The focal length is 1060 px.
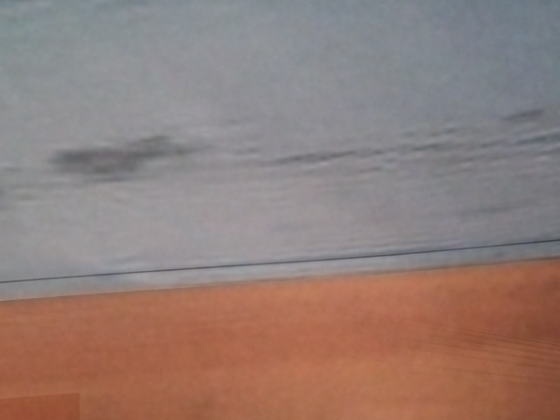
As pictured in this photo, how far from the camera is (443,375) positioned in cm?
20.8

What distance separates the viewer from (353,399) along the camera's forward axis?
208 mm

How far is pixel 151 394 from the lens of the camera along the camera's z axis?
21.3 cm

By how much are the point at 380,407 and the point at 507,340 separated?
0.028 meters

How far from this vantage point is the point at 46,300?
0.221 metres

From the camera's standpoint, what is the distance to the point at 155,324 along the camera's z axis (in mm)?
217

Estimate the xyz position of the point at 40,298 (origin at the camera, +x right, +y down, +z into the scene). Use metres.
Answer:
(-0.050, 0.018, 0.221)

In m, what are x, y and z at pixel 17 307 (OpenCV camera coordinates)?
(-0.055, 0.020, 0.221)

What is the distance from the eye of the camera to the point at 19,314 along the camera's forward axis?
221mm

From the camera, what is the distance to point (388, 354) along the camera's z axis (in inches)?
8.28

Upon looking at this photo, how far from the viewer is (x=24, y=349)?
21.8cm

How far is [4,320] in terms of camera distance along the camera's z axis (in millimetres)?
221

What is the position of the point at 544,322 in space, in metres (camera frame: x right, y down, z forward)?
(0.053, 0.022, 0.209)
